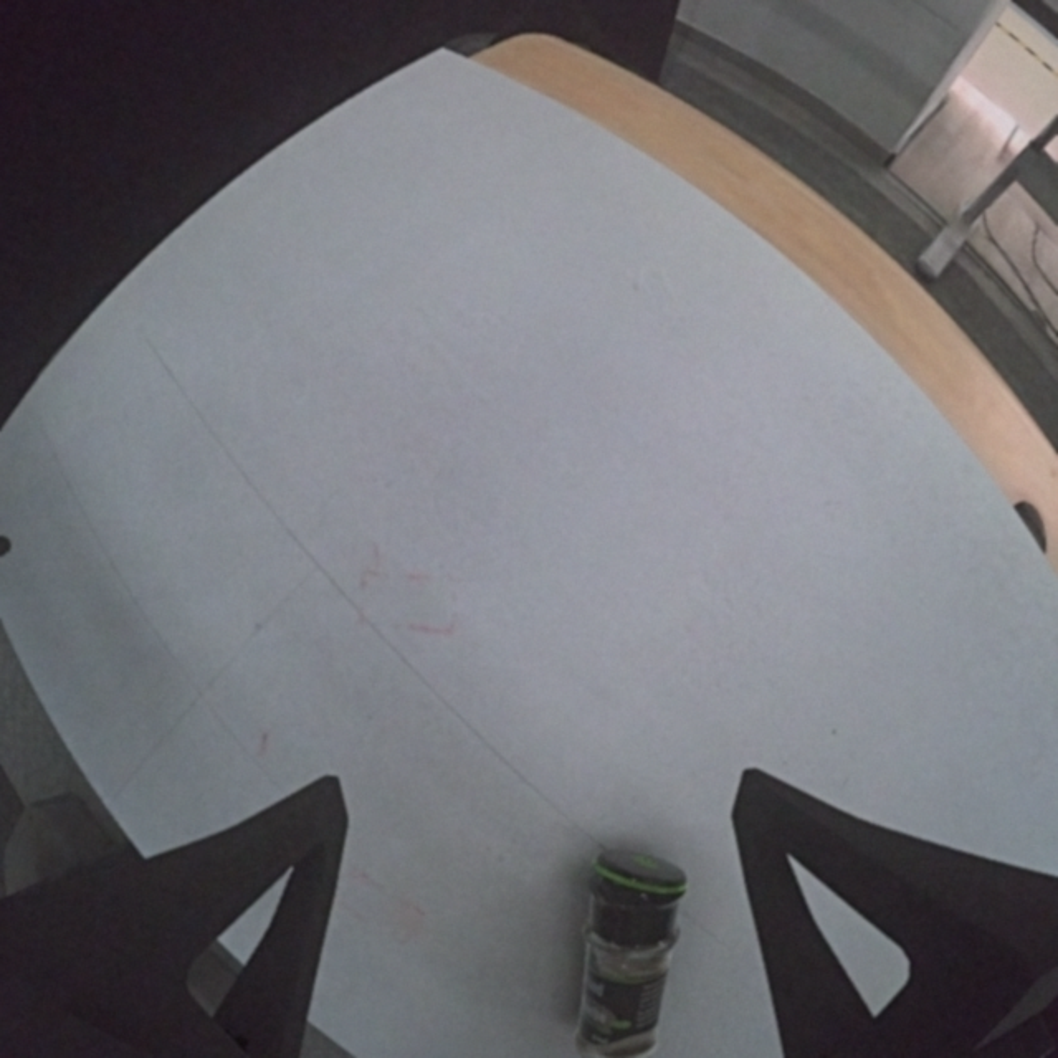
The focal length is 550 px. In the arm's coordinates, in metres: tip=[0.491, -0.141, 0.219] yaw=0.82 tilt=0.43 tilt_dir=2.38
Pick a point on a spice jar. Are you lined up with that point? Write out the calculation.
Spice jar: at (632, 1000)
Where the gripper would land: (532, 709)
Error right in the image ≈ 0.042 m
Error up in the image ≈ -0.127 m
Image right, in the arm's axes = (cos(yaw), sin(yaw)) = (cos(0.82), sin(0.82)) = (0.682, 0.731)
Image up, in the arm's axes = (-sin(yaw), cos(yaw)) = (-0.731, 0.682)
Move = error right · image right + error up · image up = 0.042 · (0.682, 0.731) + (-0.127) · (-0.731, 0.682) = (0.121, -0.056) m
Target = tip + move = (0.491, -0.141) + (0.121, -0.056) = (0.612, -0.197) m
Distance to move = √(0.121² + (-0.056)²) = 0.133 m
Lined up (within 0.02 m)? 0.133 ≥ 0.02, so no
